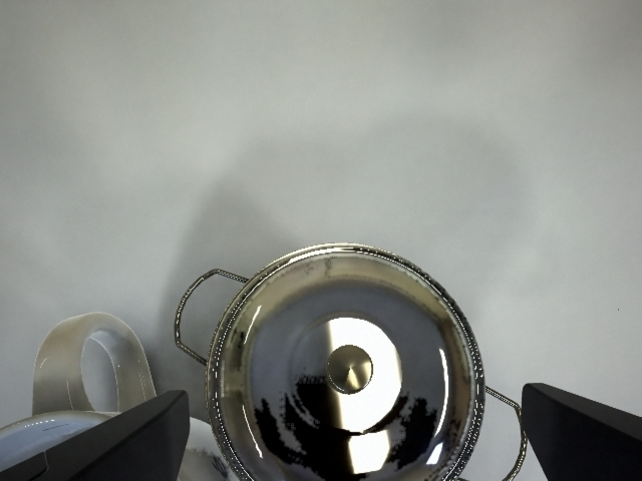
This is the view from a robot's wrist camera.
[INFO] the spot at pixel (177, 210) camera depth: 25.8 cm
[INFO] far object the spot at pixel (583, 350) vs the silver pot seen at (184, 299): the spot at pixel (583, 350)
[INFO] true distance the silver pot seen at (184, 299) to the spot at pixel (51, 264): 11.4 cm
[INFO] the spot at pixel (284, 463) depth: 14.4 cm
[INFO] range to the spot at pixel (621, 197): 26.3 cm
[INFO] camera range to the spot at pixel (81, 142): 27.3 cm
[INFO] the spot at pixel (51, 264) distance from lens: 24.6 cm
